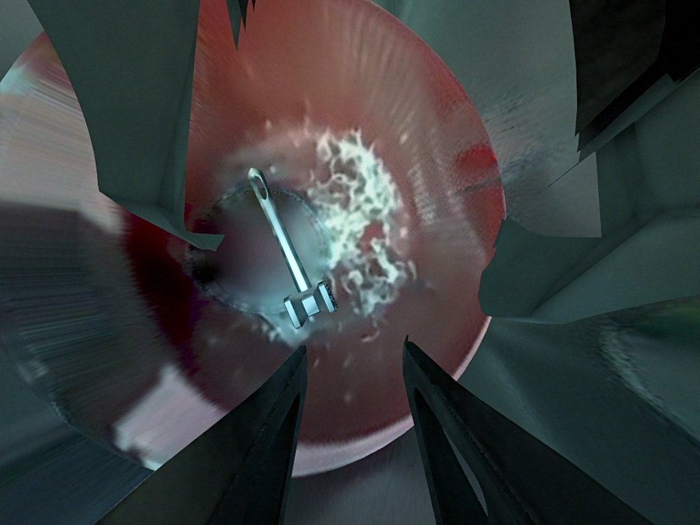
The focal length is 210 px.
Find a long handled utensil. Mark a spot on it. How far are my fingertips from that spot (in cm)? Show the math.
Where the fingertips would meet: pixel (355, 353), depth ≈ 10.1 cm
Long handled utensil: pixel (297, 267), depth ≈ 29.7 cm
Ahead = object depth − fingertip depth = 29.7 − 10.1 = 19.6 cm
Right of the fingertips ≈ -7.5 cm
Down from the fingertips ≈ -3.6 cm
Straight-line distance = √(ahead² + right² + down²) = √(19.6² + (-7.5)² + (-3.6)²) = 21.3 cm
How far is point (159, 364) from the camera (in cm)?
23.3
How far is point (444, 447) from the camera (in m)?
0.075
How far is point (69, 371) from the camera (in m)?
0.177
